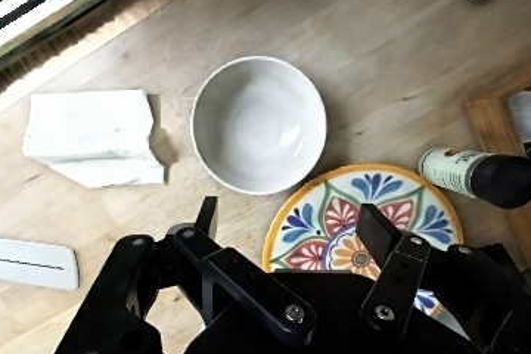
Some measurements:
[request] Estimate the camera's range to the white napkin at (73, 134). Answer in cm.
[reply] 30.8
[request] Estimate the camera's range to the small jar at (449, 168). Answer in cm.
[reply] 28.8
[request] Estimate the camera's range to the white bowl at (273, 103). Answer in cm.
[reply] 31.9
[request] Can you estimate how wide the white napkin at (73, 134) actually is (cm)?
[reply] 13.9
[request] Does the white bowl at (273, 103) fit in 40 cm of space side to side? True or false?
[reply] True
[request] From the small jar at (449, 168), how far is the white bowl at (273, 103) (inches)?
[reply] 8.2
